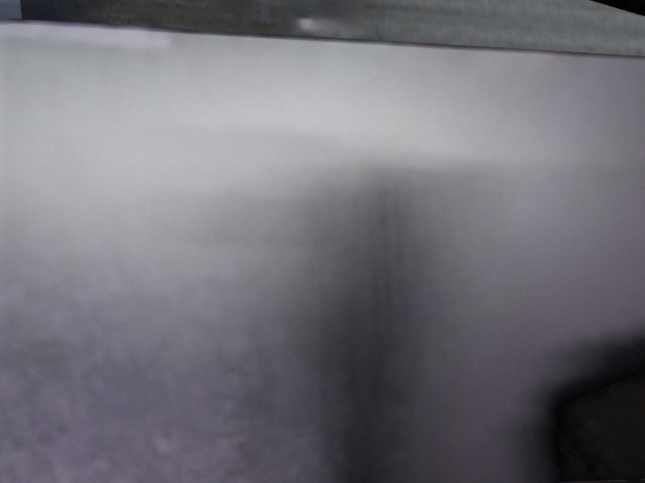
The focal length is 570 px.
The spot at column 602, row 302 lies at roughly 4.7 inches from the camera.
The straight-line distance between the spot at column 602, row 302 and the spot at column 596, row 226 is 0.7 inches.
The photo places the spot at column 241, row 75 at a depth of 4.0 inches.
